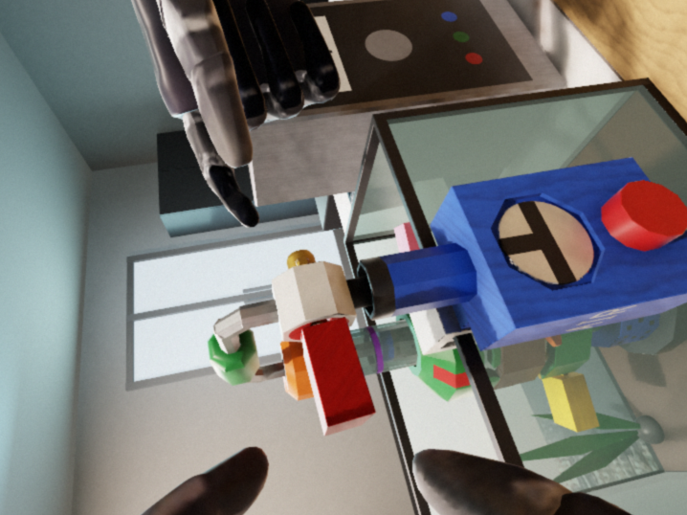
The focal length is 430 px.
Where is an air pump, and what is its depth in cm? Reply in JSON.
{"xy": [510, 230], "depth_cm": 14.2}
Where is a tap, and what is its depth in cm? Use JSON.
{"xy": [332, 339], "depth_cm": 12.1}
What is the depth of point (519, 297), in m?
0.129
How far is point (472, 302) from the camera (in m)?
0.147
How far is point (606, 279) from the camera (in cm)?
13.2
